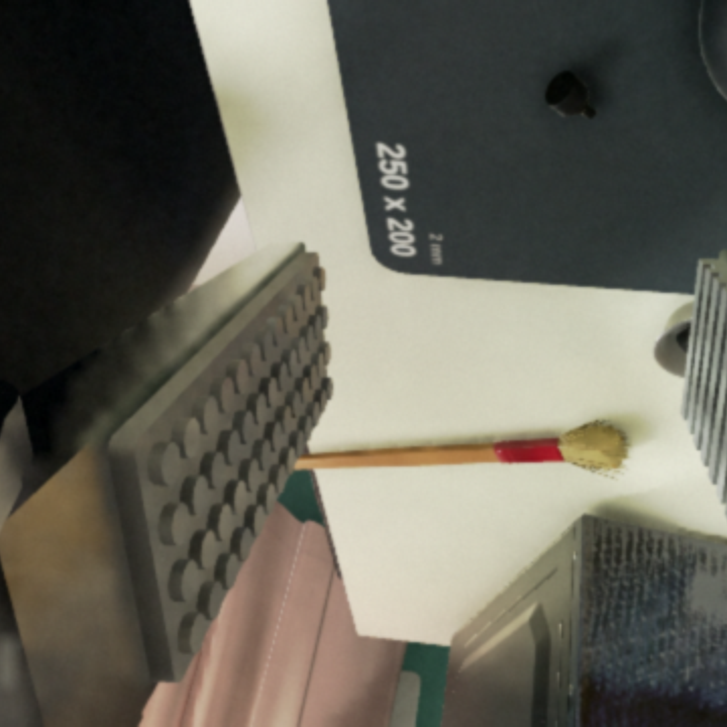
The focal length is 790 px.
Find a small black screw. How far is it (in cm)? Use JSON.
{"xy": [562, 97], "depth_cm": 22.3}
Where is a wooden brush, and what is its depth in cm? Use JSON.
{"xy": [598, 437], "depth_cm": 38.8}
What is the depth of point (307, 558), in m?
1.134
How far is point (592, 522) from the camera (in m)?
0.468
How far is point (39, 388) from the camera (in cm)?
5.9
